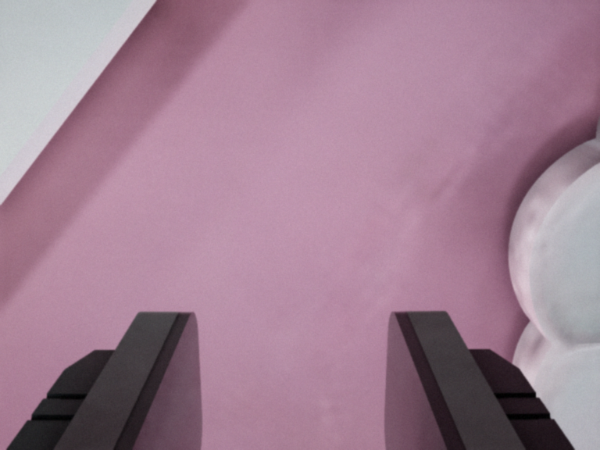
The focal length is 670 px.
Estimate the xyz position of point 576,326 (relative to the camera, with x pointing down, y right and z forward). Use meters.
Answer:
(0.025, 0.068, 0.164)

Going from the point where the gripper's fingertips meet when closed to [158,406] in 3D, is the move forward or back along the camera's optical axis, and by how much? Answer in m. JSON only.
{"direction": "back", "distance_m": 0.018}

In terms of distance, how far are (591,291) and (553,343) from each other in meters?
0.02

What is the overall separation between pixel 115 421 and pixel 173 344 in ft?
0.05

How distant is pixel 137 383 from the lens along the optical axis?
0.07m

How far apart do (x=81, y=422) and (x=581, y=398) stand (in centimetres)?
15.1

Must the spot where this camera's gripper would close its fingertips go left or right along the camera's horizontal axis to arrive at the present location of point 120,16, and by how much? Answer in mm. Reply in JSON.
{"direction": "left", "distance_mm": 33}

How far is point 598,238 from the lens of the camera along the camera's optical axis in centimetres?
16.3

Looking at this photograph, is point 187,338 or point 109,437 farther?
point 187,338

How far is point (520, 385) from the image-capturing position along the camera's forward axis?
74 millimetres

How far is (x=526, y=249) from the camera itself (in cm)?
15.7

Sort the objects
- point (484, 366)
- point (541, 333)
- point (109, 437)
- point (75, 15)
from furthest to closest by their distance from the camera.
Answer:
point (541, 333) > point (75, 15) > point (484, 366) > point (109, 437)

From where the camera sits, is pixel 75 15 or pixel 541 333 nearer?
pixel 75 15

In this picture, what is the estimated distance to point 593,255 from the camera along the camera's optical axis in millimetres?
164

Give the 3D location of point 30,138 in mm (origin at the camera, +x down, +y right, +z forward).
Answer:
(-17, -54, 134)

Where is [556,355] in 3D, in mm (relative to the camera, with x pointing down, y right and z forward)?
(32, 63, 163)

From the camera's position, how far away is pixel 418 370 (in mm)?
69

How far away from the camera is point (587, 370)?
17.3 centimetres

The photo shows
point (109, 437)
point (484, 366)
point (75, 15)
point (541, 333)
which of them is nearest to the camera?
point (109, 437)

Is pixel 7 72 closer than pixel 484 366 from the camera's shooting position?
No

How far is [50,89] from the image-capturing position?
0.13m

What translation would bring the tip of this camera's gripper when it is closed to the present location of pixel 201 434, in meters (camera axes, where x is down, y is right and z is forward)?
(0.006, -0.013, 0.008)

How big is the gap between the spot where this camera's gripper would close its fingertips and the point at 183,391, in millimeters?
14

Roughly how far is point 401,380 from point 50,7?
9.6cm

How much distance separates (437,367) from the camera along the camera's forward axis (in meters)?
0.07

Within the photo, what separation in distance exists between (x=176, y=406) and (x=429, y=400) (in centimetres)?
2.8
